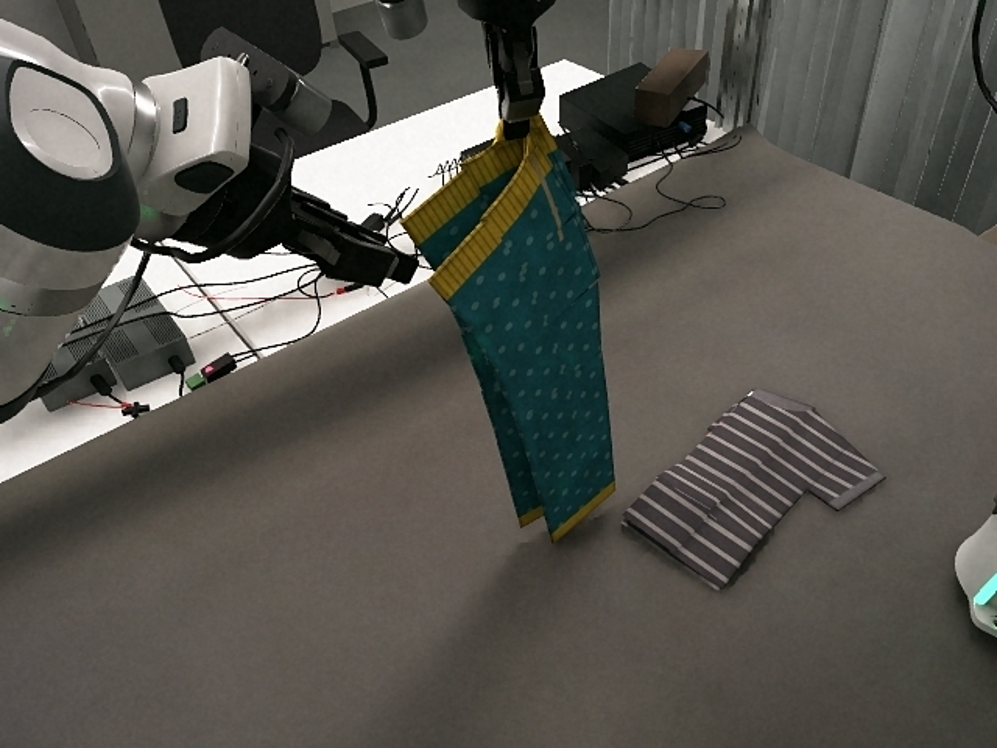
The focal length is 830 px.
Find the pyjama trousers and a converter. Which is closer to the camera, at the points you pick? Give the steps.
Pyjama trousers: at (494, 278), depth ≈ 75.0 cm
Converter: at (195, 382), depth ≈ 135.1 cm
Comparison: 75.0 < 135.1
Answer: pyjama trousers
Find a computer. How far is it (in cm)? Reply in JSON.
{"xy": [612, 103], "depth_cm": 188.4}
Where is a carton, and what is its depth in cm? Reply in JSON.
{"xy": [689, 66], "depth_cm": 182.6}
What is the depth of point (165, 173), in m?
0.456
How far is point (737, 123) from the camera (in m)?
1.865
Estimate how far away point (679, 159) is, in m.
1.805
